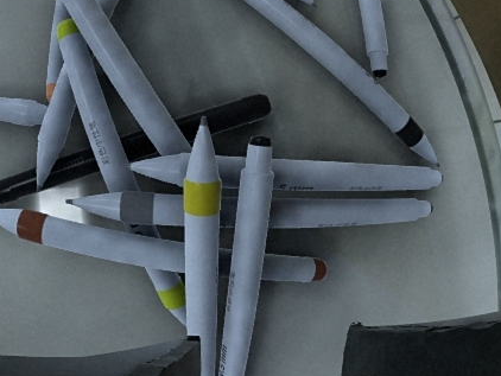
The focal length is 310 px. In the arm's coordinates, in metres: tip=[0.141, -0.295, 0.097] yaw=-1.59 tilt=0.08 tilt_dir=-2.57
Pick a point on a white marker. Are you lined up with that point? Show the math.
White marker: pixel (81, 235)
Spot straight below the gripper: (253, 298)
Error right in the image: about -0.053 m
Error up in the image: about 0.020 m
Image right, in the arm's axes = (cos(yaw), sin(yaw)) = (cos(-1.59), sin(-1.59)) = (-0.019, -1.000)
Image up, in the arm's axes = (-sin(yaw), cos(yaw)) = (1.000, -0.019)
Move = error right * image right + error up * image up = -0.053 * (-0.019, -1.000) + 0.020 * (1.000, -0.019) = (0.021, 0.053) m
Goal = tip + move = (0.141, -0.295) + (0.021, 0.053) = (0.162, -0.242) m
Length of the move = sqrt(0.021^2 + 0.053^2) = 0.057 m
Lined up (within 0.02 m)? 0.057 >= 0.02, so no
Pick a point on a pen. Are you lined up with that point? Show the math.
Pen: pixel (373, 42)
Spot straight below the gripper: (253, 298)
Error right in the image: about 0.052 m
Error up in the image: about 0.091 m
Image right, in the arm's axes = (cos(yaw), sin(yaw)) = (cos(-1.59), sin(-1.59)) = (-0.019, -1.000)
Image up, in the arm's axes = (-sin(yaw), cos(yaw)) = (1.000, -0.019)
Move = error right * image right + error up * image up = 0.052 * (-0.019, -1.000) + 0.091 * (1.000, -0.019) = (0.090, -0.054) m
Goal = tip + move = (0.141, -0.295) + (0.090, -0.054) = (0.231, -0.349) m
Length of the move = sqrt(0.090^2 + (-0.054)^2) = 0.105 m
Lined up (within 0.02 m)? 0.105 >= 0.02, so no
